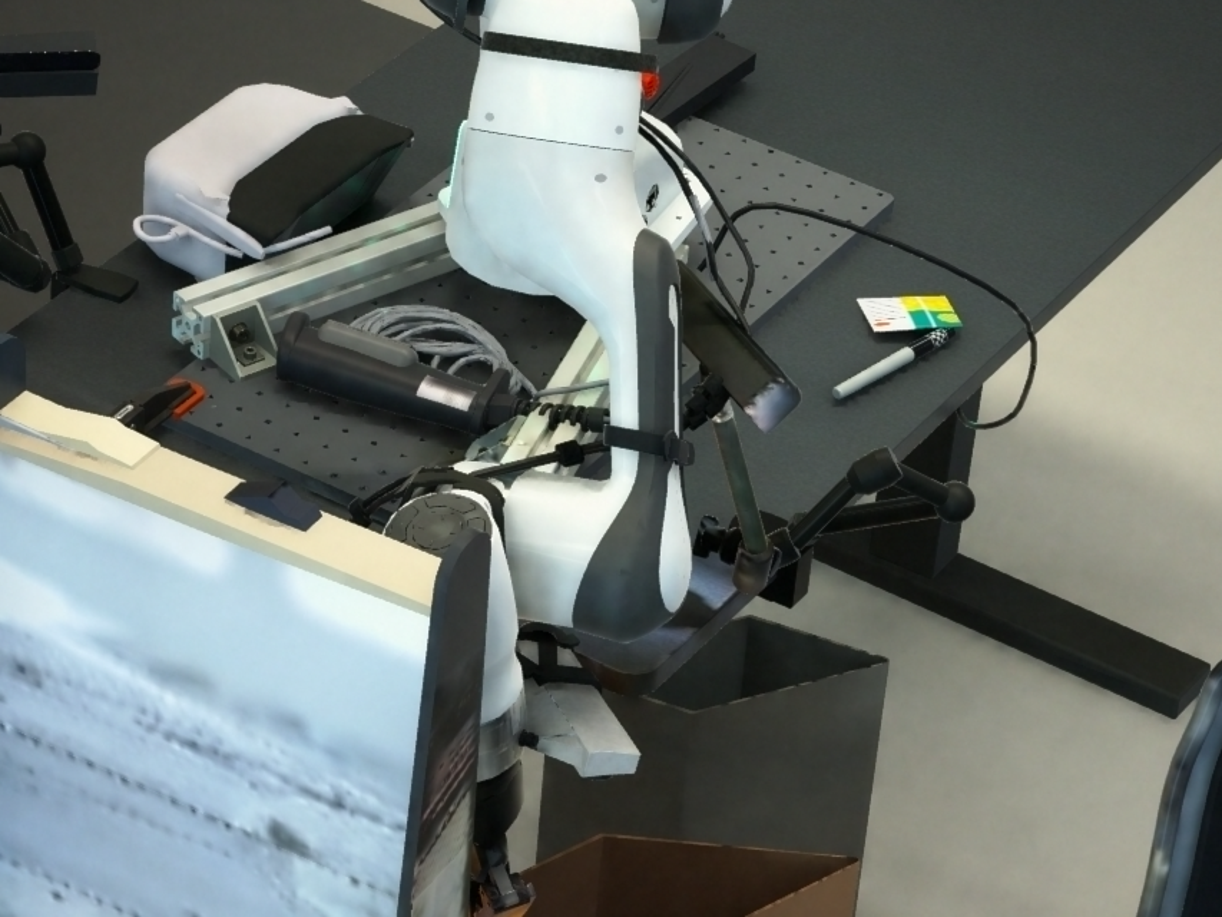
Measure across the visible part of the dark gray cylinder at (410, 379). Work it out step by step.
True size ≈ 24.8 cm
Edge pixels: (279, 343), (595, 432)
Apparent size = √((595 − 279)² + (432 − 343)²) = 328 px
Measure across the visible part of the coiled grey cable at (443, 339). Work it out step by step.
True size ≈ 13.3 cm
Edge pixels: (380, 308), (532, 384)
Apparent size = √((532 − 380)² + (384 − 308)²) = 170 px
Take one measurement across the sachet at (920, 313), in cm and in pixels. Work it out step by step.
True size ≈ 7.0 cm
Edge pixels: (865, 315), (953, 312)
Apparent size = √((953 − 865)² + (315 − 312)²) = 88 px
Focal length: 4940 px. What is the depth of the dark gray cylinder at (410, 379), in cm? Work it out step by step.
Distance = focal length × true size ÷ apparent size = 4940 × 24.8 ÷ 328 = 373.5 cm
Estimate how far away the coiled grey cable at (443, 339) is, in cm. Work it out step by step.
Distance = focal length × true size ÷ apparent size = 4940 × 13.3 ÷ 170 = 386.5 cm
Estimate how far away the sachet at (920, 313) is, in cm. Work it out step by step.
Distance = focal length × true size ÷ apparent size = 4940 × 7.0 ÷ 88 = 393.0 cm
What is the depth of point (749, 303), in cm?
381.0
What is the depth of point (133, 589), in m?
3.07
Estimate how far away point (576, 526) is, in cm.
313.9
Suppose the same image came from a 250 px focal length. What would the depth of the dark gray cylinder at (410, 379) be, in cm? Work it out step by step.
Distance = focal length × true size ÷ apparent size = 250 × 24.8 ÷ 328 = 18.9 cm
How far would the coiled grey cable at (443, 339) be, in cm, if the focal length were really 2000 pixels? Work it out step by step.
Distance = focal length × true size ÷ apparent size = 2000 × 13.3 ÷ 170 = 156.5 cm
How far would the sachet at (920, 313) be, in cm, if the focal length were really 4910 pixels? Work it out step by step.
Distance = focal length × true size ÷ apparent size = 4910 × 7.0 ÷ 88 = 390.6 cm
